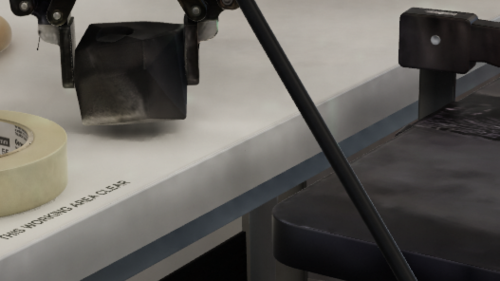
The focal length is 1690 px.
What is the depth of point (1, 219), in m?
0.83
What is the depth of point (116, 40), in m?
0.94
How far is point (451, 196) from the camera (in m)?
0.71
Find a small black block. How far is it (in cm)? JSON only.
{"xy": [130, 79], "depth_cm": 93.0}
